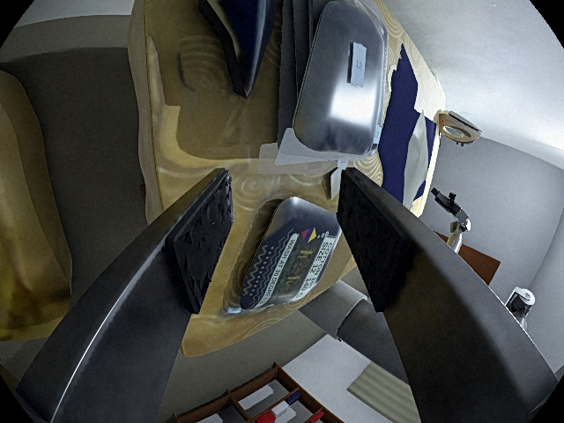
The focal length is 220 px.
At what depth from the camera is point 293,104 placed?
0.864 feet

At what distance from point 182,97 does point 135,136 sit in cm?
79.6

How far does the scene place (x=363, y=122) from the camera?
27.5 centimetres

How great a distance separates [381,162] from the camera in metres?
0.519

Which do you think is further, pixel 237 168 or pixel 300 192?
pixel 300 192

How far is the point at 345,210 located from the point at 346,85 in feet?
0.712

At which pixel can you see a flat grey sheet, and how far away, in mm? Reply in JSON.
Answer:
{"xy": [418, 172], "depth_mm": 679}

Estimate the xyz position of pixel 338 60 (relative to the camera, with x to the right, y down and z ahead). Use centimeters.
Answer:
(6.3, -16.8, 20.5)

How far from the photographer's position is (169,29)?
0.144 m

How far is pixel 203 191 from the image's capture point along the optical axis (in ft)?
0.202

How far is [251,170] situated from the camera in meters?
0.277

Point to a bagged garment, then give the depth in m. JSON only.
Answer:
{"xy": [335, 93], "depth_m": 0.219}

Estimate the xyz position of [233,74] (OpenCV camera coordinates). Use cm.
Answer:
(-4.7, -13.5, 19.0)

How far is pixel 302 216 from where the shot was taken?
1.122 ft

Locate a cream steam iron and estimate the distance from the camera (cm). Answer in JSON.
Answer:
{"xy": [463, 125], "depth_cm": 77.5}

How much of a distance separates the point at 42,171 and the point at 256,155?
870 mm

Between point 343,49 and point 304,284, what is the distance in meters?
0.391

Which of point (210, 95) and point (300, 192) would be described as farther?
point (300, 192)

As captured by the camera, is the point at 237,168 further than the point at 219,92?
Yes

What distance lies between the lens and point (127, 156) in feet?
2.518
